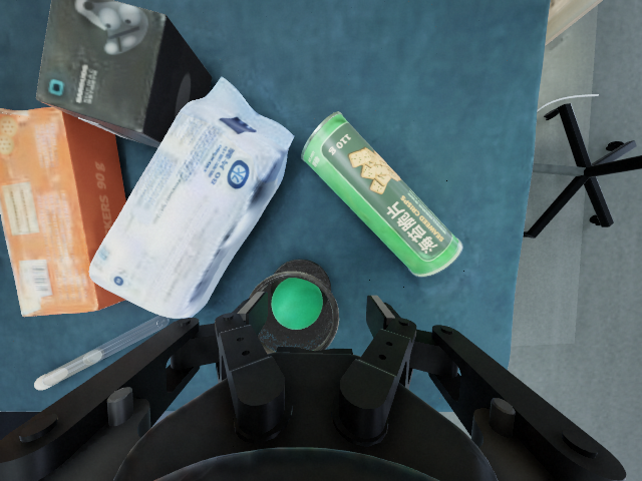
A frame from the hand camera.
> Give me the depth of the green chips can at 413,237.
20.2 cm.
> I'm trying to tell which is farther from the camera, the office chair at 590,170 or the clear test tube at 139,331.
The office chair.
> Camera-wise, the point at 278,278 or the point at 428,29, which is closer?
The point at 278,278.
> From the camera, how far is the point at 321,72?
24.6 cm.
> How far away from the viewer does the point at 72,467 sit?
4.4 cm.
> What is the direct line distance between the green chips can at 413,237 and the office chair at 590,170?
128.4 cm.
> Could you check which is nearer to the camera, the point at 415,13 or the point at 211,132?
The point at 211,132.
